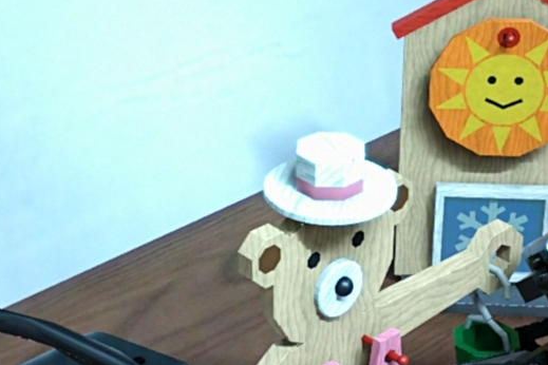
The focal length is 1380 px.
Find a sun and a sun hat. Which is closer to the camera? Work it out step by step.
Sun: at (497, 75), depth ≈ 104.1 cm
Sun hat: at (336, 195), depth ≈ 73.0 cm
Depths: 73.0 < 104.1
Closer: sun hat
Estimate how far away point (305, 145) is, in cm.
74.1
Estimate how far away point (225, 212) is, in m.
1.268
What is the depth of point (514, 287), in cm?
112.9
